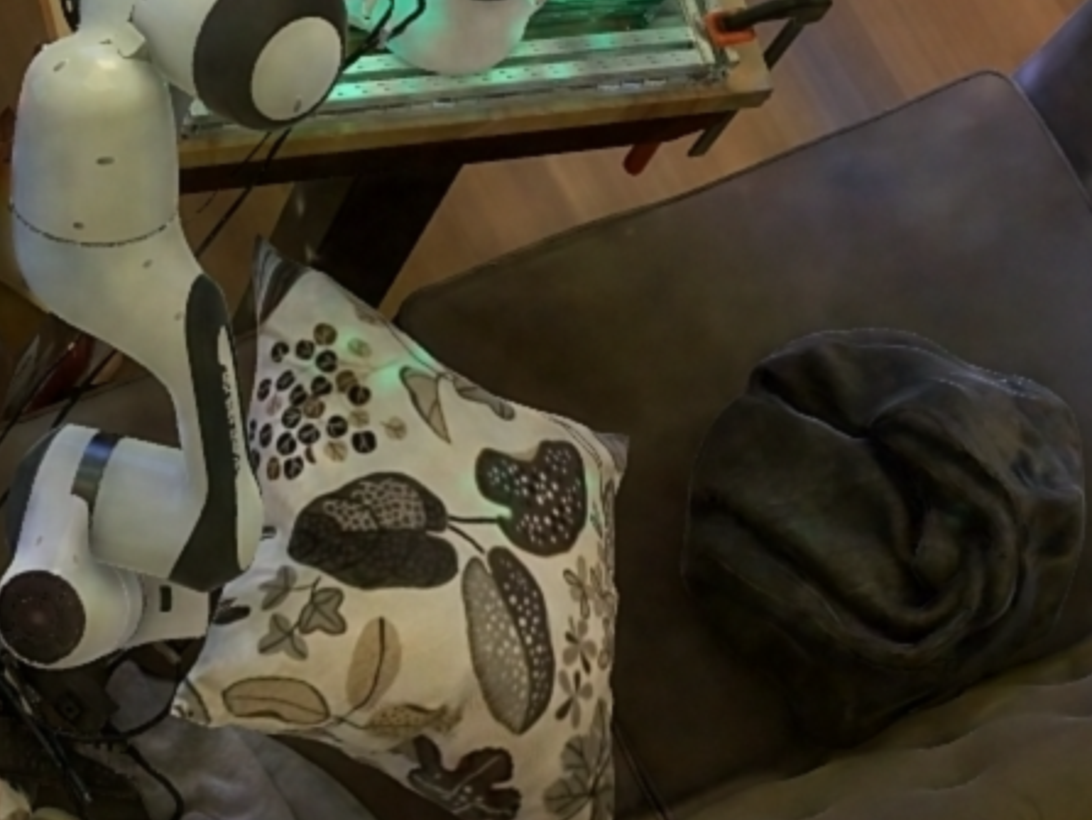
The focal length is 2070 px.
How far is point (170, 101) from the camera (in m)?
1.320
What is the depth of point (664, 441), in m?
2.047
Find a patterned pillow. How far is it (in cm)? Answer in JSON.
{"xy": [370, 581], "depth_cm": 162.9}
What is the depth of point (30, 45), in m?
2.540
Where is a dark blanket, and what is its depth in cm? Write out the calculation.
Pixel: (877, 598)
Endpoints: (787, 345), (979, 673)
Span in the image = sqrt((979 - 787)^2 + (673 - 345)^2) = 380 px
True span: about 36.6 cm
Depth = focal length * true span / span in the image = 2070 * 36.6 / 380 = 199.4 cm
